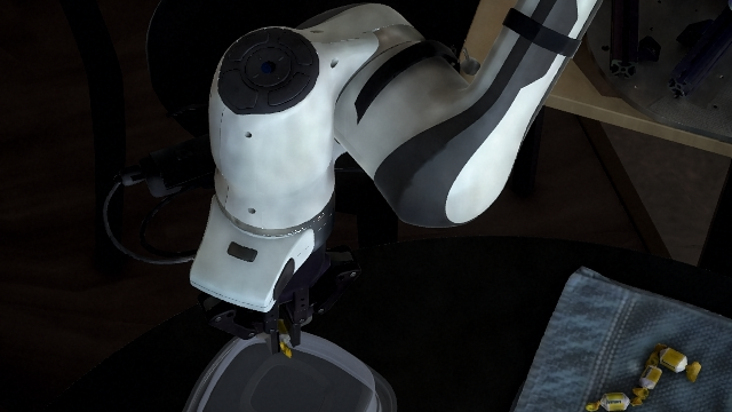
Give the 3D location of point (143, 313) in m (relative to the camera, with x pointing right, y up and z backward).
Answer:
(-0.316, -0.152, -2.475)

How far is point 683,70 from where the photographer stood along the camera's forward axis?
5.642 ft

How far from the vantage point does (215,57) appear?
2144 millimetres

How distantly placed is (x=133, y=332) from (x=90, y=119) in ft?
1.295

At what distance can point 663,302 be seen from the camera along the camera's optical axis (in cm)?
161.3

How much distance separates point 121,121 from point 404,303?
0.754 m

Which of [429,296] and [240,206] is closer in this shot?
[240,206]

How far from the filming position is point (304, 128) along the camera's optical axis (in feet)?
3.854

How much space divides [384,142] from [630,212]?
146.4 cm

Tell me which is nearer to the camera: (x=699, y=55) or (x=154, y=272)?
(x=699, y=55)

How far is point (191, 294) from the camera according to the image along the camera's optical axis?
8.191ft

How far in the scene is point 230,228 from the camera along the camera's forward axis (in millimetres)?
1265

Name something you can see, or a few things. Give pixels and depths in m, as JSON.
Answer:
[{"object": "sweet", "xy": [675, 357], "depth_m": 1.564}]

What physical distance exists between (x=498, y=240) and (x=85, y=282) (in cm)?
99.8

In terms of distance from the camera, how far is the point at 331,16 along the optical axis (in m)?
1.244

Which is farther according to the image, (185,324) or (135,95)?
(135,95)

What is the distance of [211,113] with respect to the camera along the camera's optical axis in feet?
3.927

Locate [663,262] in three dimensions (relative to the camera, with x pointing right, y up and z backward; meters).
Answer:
(0.282, -0.054, -1.651)
